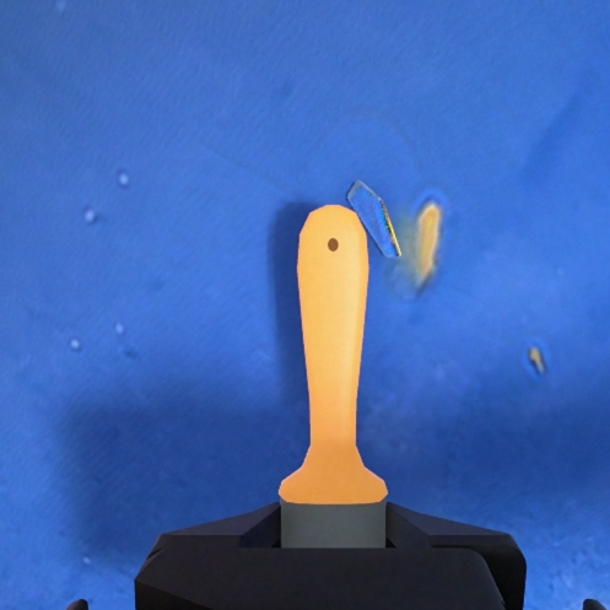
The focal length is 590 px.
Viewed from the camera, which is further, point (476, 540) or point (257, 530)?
point (257, 530)

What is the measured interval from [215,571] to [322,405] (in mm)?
72

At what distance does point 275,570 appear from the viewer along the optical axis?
11.2 cm

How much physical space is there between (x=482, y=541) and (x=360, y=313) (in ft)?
0.249

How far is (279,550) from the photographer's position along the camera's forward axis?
11.6 centimetres

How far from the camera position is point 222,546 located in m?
0.118

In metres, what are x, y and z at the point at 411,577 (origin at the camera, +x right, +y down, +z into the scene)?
(0.021, 0.052, 0.108)

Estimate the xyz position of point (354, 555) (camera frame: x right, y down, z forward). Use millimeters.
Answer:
(10, 51, 115)

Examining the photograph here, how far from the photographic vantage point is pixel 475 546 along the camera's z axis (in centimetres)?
11.7

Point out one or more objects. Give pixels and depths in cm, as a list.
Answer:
- small translucent scrap (360, 195): 19.9 cm
- orange handled brush (325, 486): 17.9 cm

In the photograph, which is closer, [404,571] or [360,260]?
[404,571]

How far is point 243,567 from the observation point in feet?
0.371

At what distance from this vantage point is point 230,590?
0.108 m

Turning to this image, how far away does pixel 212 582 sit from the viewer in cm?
11.0

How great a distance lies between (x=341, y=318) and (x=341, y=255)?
1.8 centimetres

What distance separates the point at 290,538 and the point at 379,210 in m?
0.111

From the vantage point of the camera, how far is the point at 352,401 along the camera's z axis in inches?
6.97
